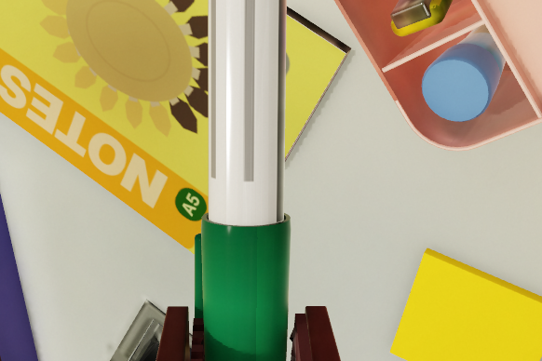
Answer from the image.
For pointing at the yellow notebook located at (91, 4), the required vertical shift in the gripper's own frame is down.
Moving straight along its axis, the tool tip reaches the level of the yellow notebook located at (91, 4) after 14.4 inches.
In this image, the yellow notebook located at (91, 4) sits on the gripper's left.
